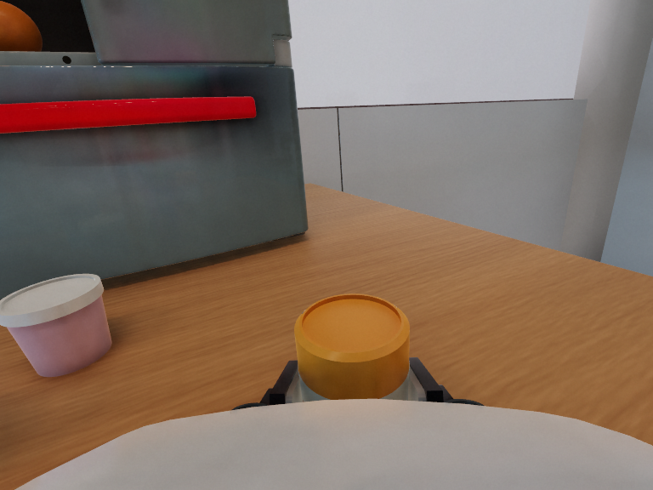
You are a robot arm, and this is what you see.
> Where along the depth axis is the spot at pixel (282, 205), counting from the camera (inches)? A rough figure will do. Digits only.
15
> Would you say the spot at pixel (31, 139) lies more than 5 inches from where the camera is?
yes
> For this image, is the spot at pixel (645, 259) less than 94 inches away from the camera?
yes
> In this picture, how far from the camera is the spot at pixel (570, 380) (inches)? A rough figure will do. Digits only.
7
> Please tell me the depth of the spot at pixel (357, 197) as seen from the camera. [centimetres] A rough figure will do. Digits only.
65
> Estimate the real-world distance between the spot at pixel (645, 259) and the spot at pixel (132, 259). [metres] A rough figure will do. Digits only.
1.87
